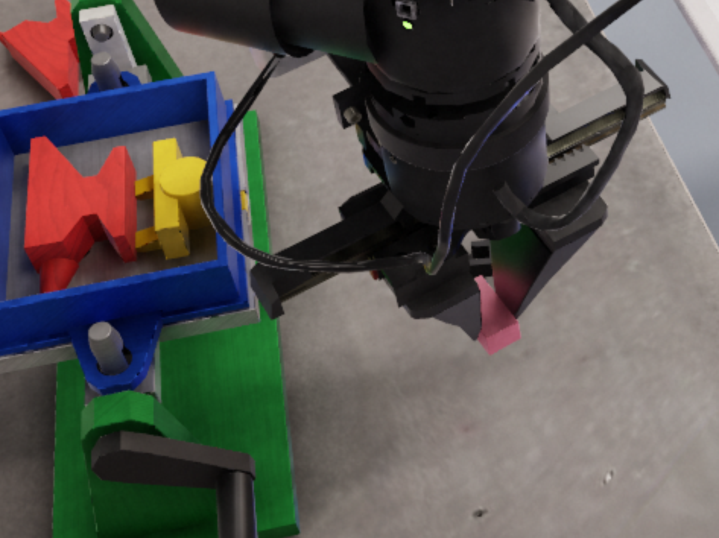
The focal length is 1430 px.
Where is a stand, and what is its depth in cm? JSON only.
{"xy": [219, 461], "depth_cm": 56.7}
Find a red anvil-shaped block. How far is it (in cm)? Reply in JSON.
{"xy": [73, 202], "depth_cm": 61.1}
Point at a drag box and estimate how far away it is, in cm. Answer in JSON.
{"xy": [57, 315], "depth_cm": 57.6}
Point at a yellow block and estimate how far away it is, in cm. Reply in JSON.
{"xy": [180, 199], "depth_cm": 60.7}
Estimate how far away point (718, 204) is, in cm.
169.4
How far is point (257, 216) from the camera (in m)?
0.723
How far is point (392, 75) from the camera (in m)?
0.438
